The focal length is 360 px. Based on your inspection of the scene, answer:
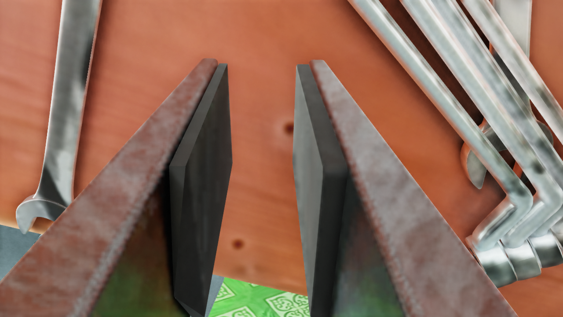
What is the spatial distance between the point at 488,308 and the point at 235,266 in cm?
15.8

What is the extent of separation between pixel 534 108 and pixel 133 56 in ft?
0.49

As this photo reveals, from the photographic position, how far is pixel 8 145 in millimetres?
138

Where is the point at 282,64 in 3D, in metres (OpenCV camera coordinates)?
(0.000, -0.033, 0.126)

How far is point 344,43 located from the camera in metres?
0.12

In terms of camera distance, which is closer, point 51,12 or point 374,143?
point 374,143

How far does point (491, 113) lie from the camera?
11.7cm

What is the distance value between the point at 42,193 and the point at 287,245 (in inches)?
4.14

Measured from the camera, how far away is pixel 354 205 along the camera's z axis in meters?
0.04

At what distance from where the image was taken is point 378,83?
0.13m

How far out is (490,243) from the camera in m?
0.15

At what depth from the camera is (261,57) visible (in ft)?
0.41

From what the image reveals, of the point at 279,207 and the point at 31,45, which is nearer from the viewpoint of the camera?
the point at 31,45

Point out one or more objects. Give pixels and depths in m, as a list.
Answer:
- long offset ring wrench [480,238]: 0.149 m
- combination wrench [39,204]: 0.145 m

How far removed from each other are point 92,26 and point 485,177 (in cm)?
16.0

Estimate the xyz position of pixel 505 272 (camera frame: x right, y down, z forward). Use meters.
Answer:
(0.092, 0.047, 0.147)

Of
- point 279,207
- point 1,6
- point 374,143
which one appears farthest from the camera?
point 279,207

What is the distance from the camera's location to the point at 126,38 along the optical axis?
0.12m
